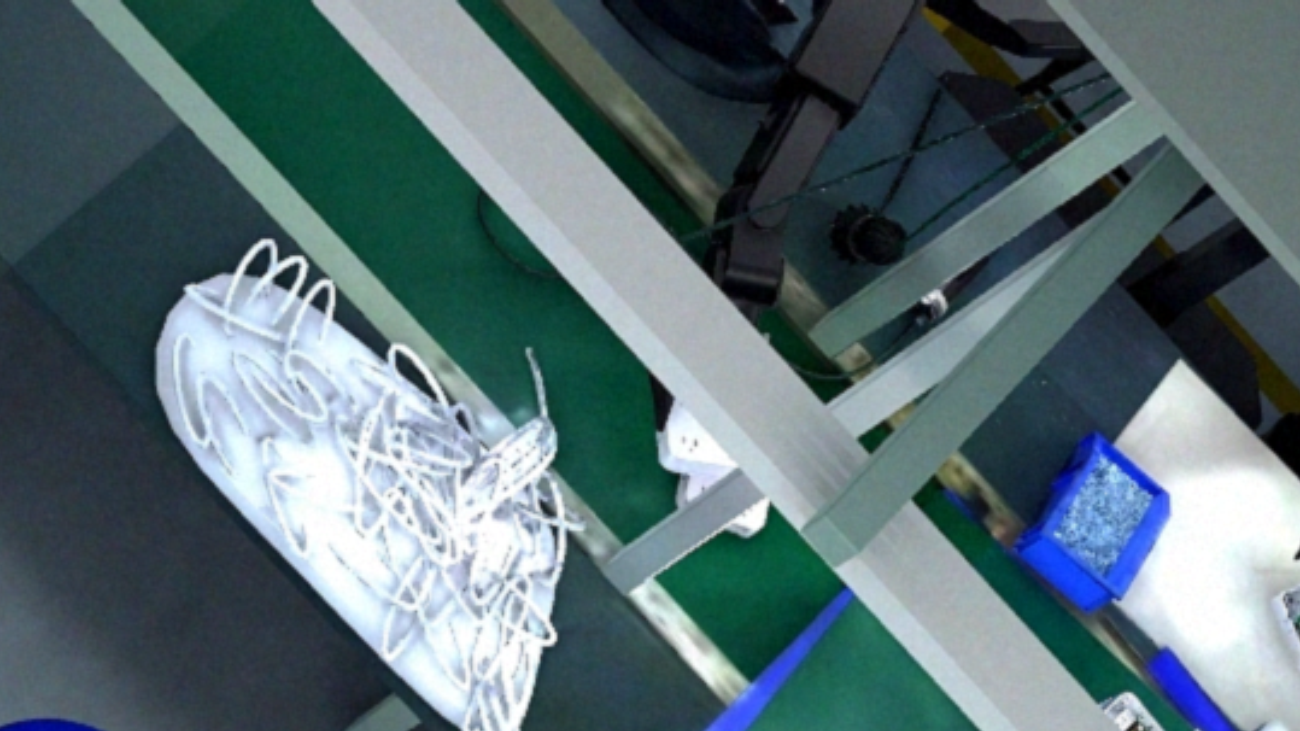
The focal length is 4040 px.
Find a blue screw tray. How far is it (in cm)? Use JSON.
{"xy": [1127, 565], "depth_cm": 433.2}
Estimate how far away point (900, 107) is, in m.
4.459
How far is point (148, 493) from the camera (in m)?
4.687
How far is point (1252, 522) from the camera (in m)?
4.512
